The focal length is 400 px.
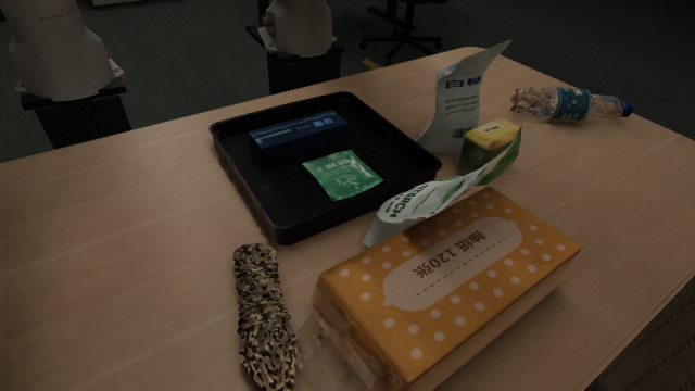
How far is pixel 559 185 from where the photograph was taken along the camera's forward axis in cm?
63.4

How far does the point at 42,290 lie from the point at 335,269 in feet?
1.09

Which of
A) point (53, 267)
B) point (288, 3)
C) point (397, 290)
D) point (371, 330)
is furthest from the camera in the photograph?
point (288, 3)

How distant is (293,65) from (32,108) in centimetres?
51.5

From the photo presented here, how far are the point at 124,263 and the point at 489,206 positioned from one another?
440mm

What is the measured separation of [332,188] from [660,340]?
2.917 feet

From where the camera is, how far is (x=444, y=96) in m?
0.60

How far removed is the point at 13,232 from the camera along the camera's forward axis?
500 mm

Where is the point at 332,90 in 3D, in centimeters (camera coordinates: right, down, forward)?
(-3.1, -22.1, 83.5)

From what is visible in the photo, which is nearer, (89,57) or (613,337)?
(613,337)

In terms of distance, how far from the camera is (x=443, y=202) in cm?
40.6

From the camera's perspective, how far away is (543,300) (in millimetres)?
467

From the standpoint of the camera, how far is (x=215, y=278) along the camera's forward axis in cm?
46.5

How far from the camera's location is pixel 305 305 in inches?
17.49

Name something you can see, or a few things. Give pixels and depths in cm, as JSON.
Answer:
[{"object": "black tray", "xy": [285, 190], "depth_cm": 58.2}, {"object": "clear bottle", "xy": [579, 101], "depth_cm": 74.5}, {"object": "green sachet", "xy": [340, 185], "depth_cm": 59.0}, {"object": "yellow tissue pack", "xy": [371, 336], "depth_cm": 33.7}, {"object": "dark blue box", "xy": [289, 146], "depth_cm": 61.2}]

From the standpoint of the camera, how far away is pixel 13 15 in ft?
2.12

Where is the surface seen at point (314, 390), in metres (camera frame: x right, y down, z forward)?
(-0.031, 0.185, 0.376)

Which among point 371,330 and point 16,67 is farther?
point 16,67
